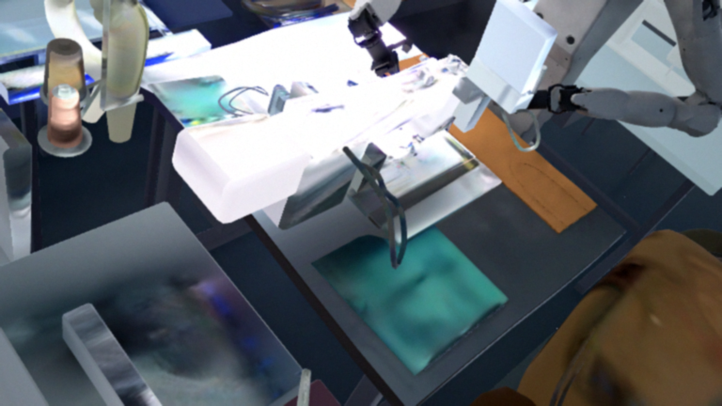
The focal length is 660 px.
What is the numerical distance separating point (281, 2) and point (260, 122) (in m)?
1.20

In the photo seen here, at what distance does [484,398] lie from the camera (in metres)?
2.06

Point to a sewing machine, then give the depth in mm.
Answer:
(313, 124), 1414 mm

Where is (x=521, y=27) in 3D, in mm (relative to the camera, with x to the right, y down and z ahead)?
(365, -400, 1504)

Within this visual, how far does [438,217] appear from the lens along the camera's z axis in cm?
178.7

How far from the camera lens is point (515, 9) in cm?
150.2

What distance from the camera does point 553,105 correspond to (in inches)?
87.27

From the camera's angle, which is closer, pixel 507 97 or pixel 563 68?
pixel 507 97

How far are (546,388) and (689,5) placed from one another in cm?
117.4

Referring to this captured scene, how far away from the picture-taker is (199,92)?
183.2 centimetres

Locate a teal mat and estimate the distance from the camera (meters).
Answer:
(389, 305), 1.550 meters

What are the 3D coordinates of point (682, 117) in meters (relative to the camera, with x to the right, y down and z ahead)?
(0.956, -0.253, 1.958)

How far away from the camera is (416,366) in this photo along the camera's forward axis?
1.46m

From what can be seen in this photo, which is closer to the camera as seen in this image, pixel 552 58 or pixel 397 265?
pixel 397 265

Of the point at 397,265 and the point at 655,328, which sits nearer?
the point at 397,265

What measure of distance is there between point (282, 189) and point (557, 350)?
1077mm

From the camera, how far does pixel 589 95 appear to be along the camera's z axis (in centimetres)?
189.5

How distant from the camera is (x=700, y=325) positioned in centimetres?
207.7

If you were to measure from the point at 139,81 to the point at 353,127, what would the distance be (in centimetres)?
64.1

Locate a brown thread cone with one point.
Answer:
[68, 96]

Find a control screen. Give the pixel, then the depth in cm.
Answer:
(520,48), 154.2 cm
